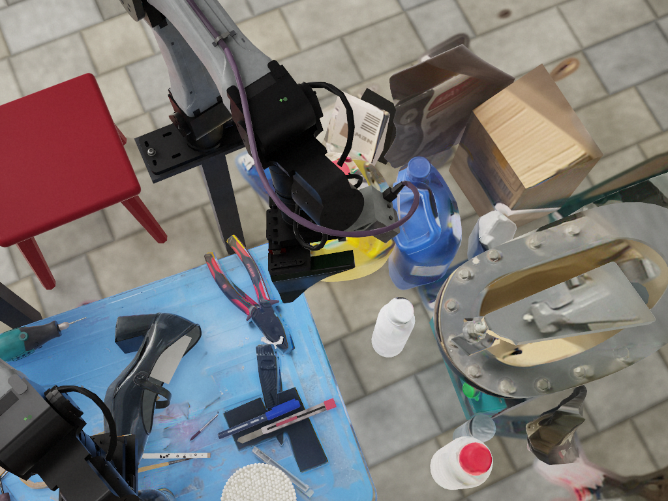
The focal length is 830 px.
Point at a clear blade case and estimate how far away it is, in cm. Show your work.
Position in the image: (305, 486)
Edges: (253, 449), (307, 489)
Apparent size = sqrt((307 - 253)^2 + (489 - 449)^2) = 67 px
True size: about 9.6 cm
Distance from the camera = focal length * true size / apparent size = 830 * 9.6 / 67 = 118.9 cm
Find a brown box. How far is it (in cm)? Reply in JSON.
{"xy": [526, 171], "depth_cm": 159.7}
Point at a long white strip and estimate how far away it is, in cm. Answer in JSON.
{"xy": [193, 454], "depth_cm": 118.8}
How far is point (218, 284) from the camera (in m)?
1.261
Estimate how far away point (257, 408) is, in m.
1.215
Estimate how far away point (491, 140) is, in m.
1.623
